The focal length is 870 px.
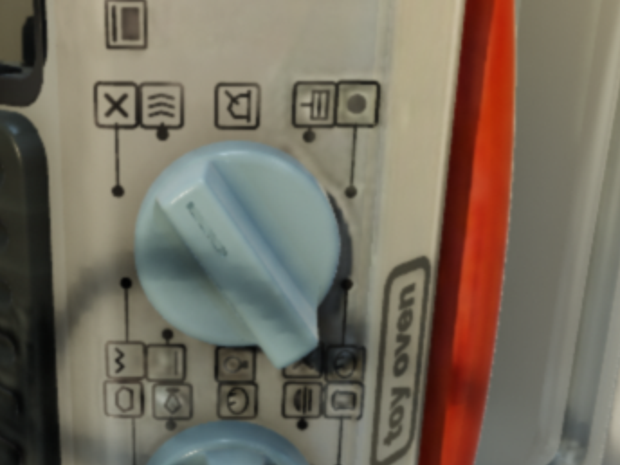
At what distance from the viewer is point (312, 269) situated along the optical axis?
0.553 feet

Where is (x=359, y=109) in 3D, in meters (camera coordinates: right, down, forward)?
(0.009, -0.023, 0.171)

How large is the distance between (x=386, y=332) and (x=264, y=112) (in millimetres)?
55

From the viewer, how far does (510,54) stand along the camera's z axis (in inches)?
8.67

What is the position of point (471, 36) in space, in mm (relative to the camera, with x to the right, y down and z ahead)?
(37, -46, 217)

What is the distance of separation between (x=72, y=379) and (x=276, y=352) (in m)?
0.055

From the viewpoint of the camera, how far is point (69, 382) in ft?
0.607

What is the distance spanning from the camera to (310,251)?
0.167 meters

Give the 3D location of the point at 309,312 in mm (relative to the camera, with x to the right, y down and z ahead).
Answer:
(0, 15, 163)

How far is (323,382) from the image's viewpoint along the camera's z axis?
18.5 cm

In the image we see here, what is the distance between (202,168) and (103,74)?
30 mm

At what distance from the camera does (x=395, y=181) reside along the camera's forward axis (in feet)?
0.588

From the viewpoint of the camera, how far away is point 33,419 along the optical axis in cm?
18.6

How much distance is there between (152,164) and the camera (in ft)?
0.552

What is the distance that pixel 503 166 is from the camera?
8.82 inches

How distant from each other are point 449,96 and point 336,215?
3.7cm
